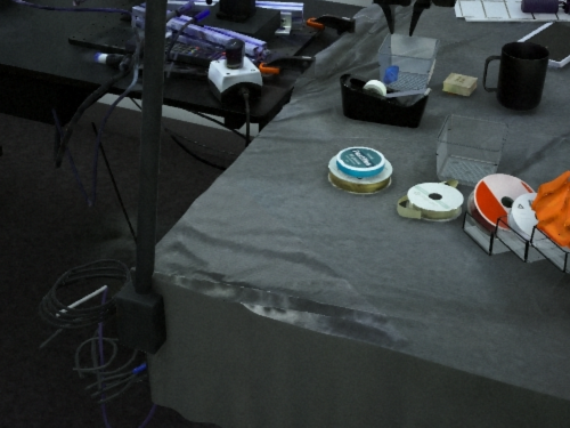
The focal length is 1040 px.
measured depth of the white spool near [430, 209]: 1.53 m
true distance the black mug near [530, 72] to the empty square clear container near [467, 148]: 0.31 m
